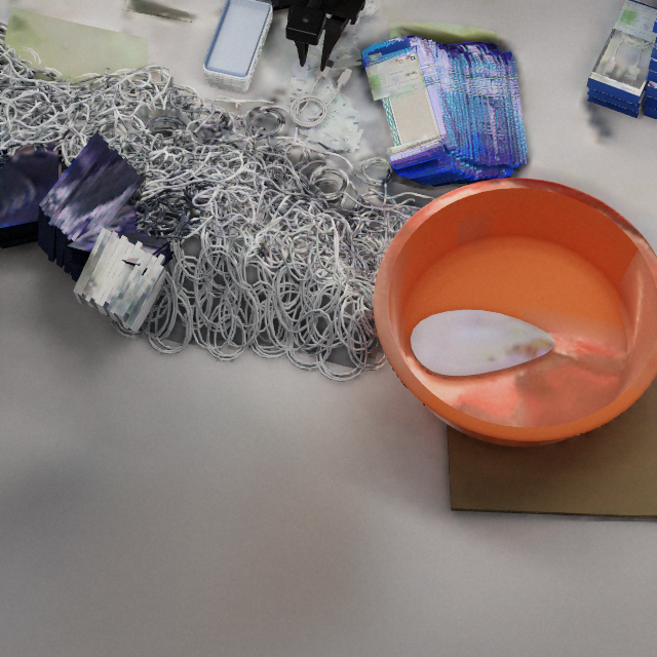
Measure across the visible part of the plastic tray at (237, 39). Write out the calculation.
Actual span ≈ 6.4 cm
Edges: (215, 25), (259, 41)
Apparent span = √((259 − 215)² + (41 − 25)²) = 47 px
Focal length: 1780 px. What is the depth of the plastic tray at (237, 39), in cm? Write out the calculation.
Depth = focal length × actual span ÷ apparent span = 1780 × 6.4 ÷ 47 = 242.4 cm
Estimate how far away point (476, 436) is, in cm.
209.8
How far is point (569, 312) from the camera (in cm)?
220.2
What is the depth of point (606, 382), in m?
2.158
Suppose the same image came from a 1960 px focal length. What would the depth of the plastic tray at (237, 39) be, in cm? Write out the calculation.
Depth = focal length × actual span ÷ apparent span = 1960 × 6.4 ÷ 47 = 266.9 cm
